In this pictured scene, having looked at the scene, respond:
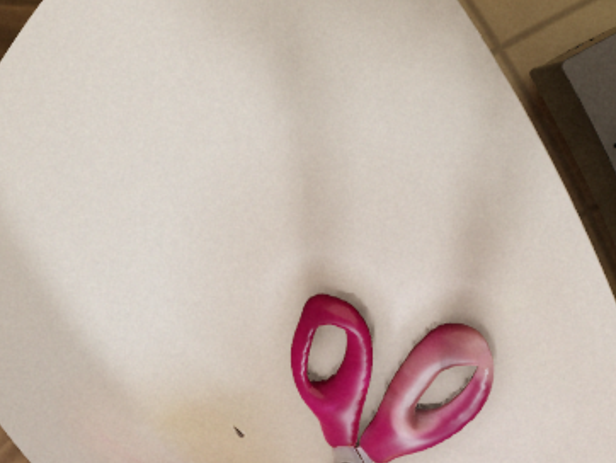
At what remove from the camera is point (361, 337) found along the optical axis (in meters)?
0.173

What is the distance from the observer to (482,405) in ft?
0.555

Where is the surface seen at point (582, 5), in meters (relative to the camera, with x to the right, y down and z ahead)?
(0.543, -0.478, 0.749)

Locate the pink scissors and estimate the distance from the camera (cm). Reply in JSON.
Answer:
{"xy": [387, 440], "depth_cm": 18.3}

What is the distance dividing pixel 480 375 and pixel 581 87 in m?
0.549

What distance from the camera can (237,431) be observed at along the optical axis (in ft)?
0.712

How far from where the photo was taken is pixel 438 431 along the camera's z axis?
17.6 cm

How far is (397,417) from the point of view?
17.9 centimetres

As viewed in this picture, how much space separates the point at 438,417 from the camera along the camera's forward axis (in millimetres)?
177

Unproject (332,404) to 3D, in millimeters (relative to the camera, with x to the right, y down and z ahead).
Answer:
(9, 73, 186)

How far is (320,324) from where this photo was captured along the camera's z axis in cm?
17.7

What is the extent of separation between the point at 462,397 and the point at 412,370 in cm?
2.5

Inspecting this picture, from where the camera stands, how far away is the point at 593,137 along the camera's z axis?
0.577m
